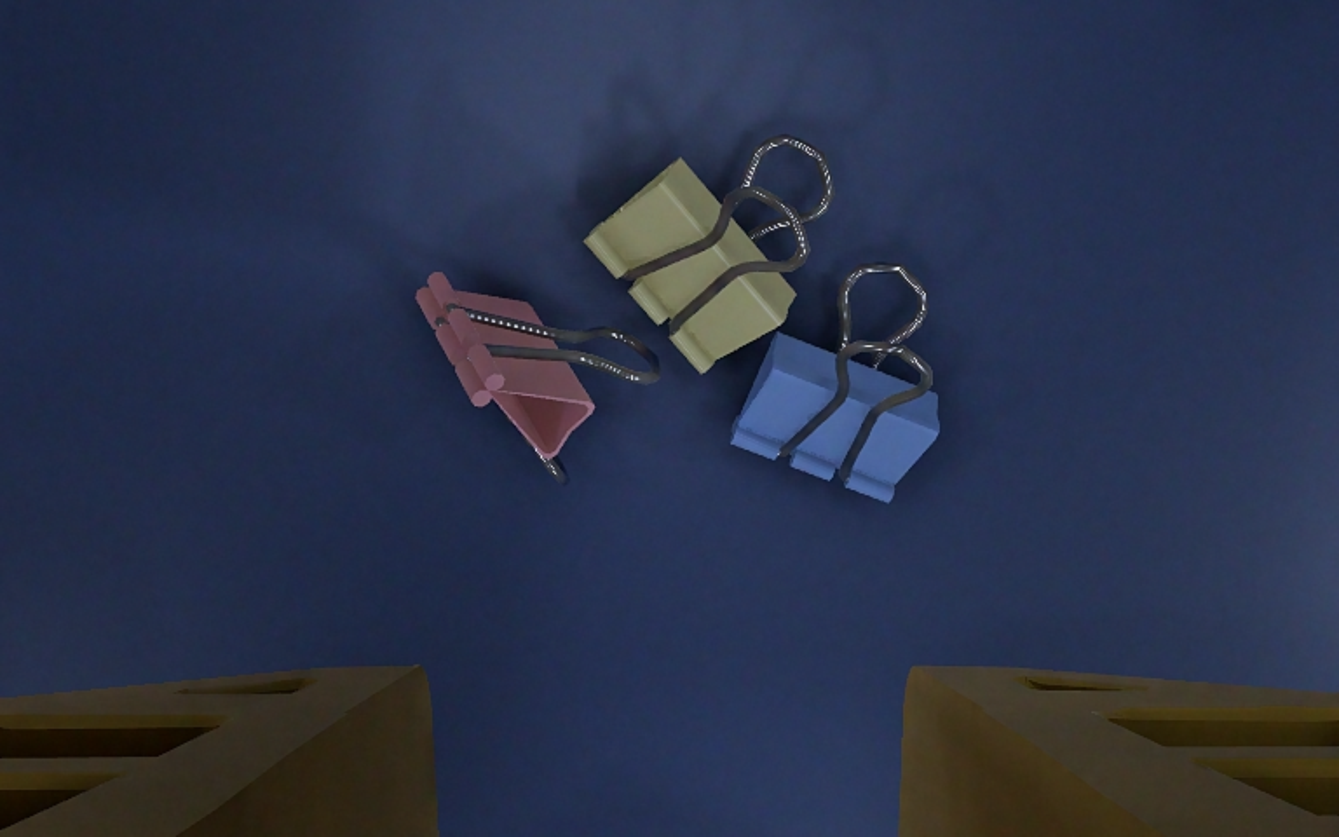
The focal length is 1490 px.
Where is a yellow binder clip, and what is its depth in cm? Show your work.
Pixel: (715, 285)
Edges: (645, 311), (826, 161)
Size in the image = sqrt((826 - 645)**2 + (311 - 161)**2) = 235 px
Real size ~ 1.9 cm
Depth = focal length * real size / size in the image = 1490 * 1.9 / 235 = 12.0 cm
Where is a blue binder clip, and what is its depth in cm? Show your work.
Pixel: (830, 424)
Edges: (814, 474), (909, 270)
Size in the image = sqrt((909 - 814)**2 + (474 - 270)**2) = 225 px
Real size ~ 1.9 cm
Depth = focal length * real size / size in the image = 1490 * 1.9 / 225 = 12.6 cm
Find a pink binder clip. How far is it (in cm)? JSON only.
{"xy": [522, 374], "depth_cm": 11.2}
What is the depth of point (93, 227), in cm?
12.1
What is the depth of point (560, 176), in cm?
12.0
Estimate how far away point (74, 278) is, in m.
0.123
